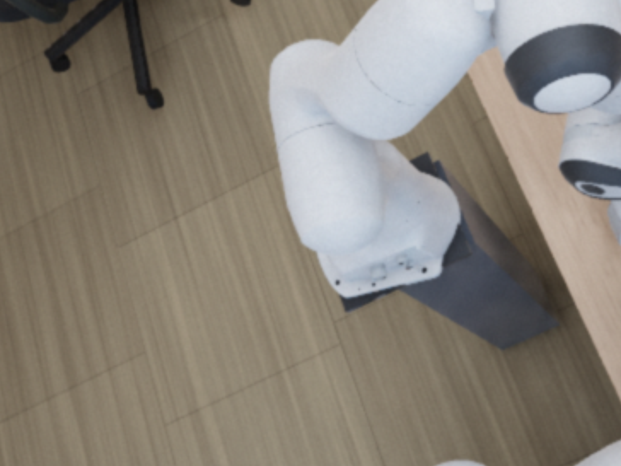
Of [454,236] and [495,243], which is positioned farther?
[495,243]

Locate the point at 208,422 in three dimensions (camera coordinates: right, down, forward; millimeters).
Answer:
(-245, 461, 2299)

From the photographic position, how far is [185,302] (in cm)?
240.8

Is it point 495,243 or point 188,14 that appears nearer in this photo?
point 495,243

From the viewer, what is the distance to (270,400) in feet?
7.375

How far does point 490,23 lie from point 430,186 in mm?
428

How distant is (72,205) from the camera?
2628 mm

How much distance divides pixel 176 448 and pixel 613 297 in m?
1.326

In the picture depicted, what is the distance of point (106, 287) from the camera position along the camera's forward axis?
2.515 metres

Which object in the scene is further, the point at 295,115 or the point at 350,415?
the point at 350,415

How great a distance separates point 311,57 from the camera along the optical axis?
1.013 m

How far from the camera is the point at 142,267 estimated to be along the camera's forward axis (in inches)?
97.88

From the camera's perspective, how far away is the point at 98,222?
2579mm

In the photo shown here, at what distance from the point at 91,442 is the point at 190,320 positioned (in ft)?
1.310

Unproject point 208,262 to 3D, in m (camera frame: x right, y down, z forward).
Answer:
(-0.259, 0.074, 2.409)

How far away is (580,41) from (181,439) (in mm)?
1790

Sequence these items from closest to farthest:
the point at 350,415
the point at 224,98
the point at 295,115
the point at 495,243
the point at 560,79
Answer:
the point at 560,79 → the point at 295,115 → the point at 495,243 → the point at 350,415 → the point at 224,98

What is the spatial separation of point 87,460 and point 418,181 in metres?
1.539

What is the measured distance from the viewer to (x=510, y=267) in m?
1.606

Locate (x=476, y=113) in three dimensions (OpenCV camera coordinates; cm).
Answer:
(40.2, -28.9, 221.1)

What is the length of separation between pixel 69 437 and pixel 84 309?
0.330 meters

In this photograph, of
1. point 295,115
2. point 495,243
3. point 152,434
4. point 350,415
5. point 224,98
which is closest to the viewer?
point 295,115

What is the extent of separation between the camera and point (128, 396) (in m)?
2.407
